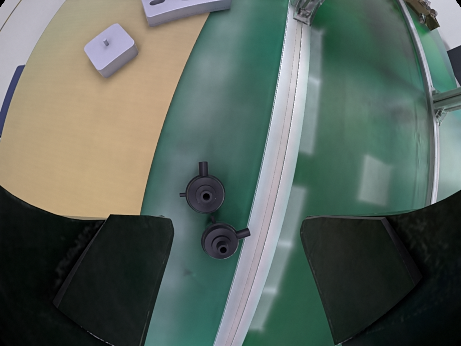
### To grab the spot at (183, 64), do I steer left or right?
Should be left.

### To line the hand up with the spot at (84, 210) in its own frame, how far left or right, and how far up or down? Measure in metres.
Move the gripper 0.166 metres left and 0.059 metres down.

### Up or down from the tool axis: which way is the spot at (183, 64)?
Go up.

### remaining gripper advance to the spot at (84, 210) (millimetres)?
Looks like 59 millimetres.

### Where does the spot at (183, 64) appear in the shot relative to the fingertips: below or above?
The spot at (183, 64) appears above the fingertips in the shot.

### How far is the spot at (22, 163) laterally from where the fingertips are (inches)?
Just about 11.1 inches left.

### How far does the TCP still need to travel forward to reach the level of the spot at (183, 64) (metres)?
That'd be 0.159 metres.

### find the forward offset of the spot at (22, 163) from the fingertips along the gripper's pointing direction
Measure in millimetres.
71 millimetres along the approach axis.

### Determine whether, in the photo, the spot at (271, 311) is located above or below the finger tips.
In the photo, the spot at (271, 311) is below the finger tips.

